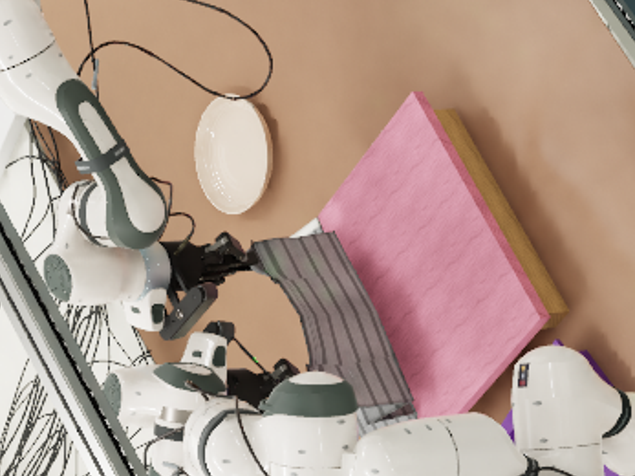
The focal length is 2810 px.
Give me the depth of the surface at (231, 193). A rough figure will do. Around 15 ft
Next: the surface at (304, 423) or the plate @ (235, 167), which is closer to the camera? The surface at (304, 423)
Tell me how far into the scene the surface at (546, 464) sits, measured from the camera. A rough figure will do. Around 12 ft
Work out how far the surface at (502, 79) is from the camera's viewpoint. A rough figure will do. Around 14 ft
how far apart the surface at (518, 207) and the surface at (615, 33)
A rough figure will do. Around 1 ft
